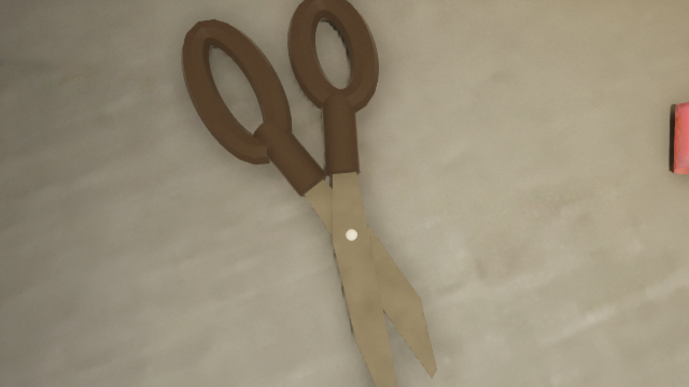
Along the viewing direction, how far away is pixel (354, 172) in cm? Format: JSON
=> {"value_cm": 24.5}
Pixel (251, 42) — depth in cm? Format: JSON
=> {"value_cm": 25.6}
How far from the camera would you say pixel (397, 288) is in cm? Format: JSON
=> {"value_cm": 23.7}
